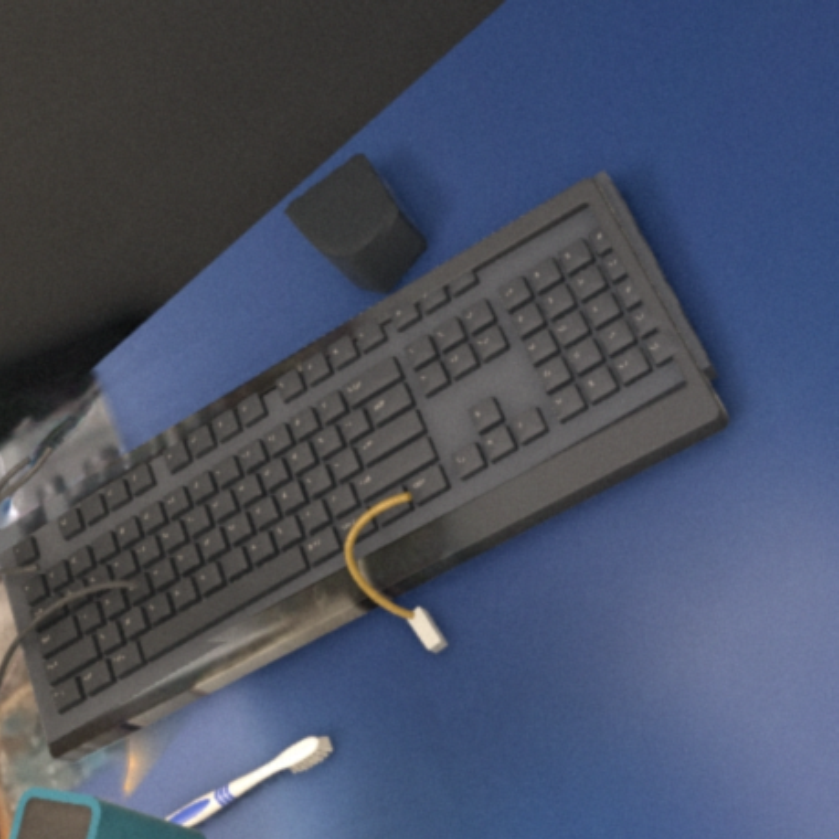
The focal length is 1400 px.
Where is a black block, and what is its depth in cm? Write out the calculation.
Location: (357, 211)
Edge pixels: (321, 181), (403, 275)
Size in the image = √((403 - 321)² + (275 - 181)²) = 125 px
True size ≈ 7.8 cm
Depth = focal length × true size / size in the image = 1400 × 7.8 / 125 = 87.4 cm
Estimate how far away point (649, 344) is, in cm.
71.9
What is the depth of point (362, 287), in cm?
85.4
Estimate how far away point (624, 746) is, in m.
0.681
